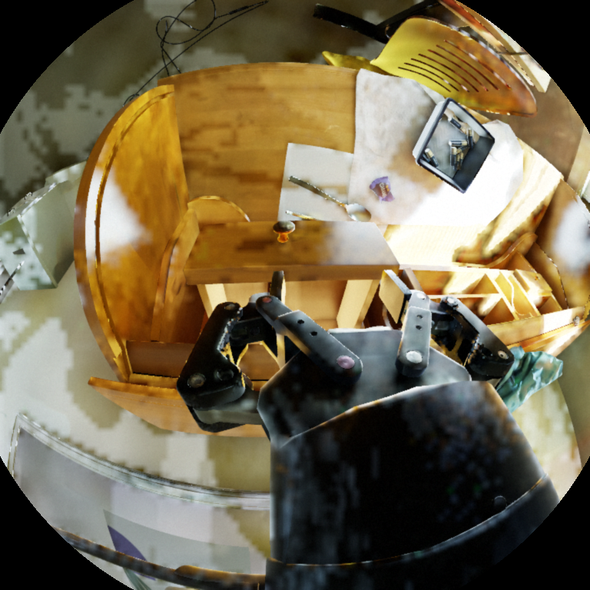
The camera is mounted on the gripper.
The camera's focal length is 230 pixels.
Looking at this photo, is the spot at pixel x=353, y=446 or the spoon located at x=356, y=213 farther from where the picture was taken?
the spoon located at x=356, y=213
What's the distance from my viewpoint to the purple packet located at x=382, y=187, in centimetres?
approximately 44.9 cm
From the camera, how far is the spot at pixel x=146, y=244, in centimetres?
approximately 29.6 cm
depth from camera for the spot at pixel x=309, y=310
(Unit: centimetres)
approximately 36.7 cm
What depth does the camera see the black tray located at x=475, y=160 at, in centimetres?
approximately 36.0 cm
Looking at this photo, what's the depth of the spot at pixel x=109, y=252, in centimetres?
approximately 21.0 cm
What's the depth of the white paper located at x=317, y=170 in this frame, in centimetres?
approximately 43.6 cm
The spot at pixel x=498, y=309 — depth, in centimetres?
approximately 41.3 cm
